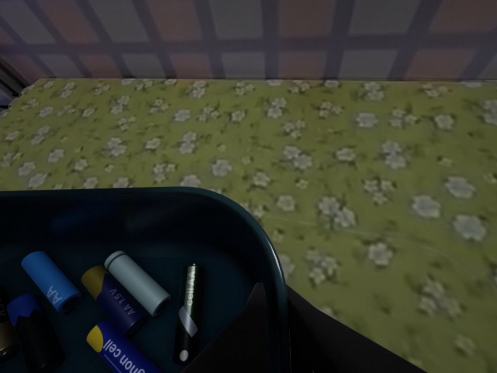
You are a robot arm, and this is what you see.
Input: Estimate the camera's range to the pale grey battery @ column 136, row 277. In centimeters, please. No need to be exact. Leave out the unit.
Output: 14
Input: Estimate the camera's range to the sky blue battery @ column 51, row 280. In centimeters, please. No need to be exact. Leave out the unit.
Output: 14
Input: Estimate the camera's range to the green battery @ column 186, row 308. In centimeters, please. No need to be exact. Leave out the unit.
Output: 13
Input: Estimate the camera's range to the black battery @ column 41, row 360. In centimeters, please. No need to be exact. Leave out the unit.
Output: 12
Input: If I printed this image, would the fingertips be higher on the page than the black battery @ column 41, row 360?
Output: yes
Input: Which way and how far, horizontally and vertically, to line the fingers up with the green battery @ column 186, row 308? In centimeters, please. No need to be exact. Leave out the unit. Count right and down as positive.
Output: -5, +2
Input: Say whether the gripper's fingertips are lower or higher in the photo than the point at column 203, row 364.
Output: higher
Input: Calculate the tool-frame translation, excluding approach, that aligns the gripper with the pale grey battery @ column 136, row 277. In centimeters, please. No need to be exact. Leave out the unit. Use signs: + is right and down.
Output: -8, +1
